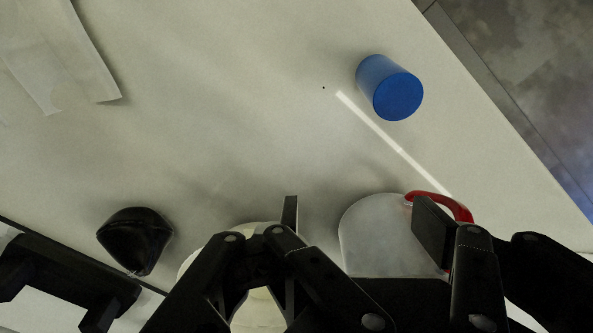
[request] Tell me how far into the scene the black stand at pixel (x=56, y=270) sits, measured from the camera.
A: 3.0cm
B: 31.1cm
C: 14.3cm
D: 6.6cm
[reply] B: 31.1cm
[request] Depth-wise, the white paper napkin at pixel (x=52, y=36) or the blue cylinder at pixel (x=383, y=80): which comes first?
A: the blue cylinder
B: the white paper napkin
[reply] A: the blue cylinder
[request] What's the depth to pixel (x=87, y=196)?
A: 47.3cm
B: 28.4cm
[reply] B: 28.4cm
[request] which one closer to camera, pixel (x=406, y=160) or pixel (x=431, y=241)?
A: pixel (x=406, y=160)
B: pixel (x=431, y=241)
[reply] B: pixel (x=431, y=241)
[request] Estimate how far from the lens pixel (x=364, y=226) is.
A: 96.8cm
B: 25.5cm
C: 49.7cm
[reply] B: 25.5cm
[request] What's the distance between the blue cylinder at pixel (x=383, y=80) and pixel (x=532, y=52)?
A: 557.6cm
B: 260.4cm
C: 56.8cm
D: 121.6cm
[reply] D: 121.6cm
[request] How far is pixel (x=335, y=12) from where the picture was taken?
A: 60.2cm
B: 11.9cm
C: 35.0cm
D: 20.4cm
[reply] D: 20.4cm
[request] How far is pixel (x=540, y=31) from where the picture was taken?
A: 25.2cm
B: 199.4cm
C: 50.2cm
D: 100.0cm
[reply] D: 100.0cm
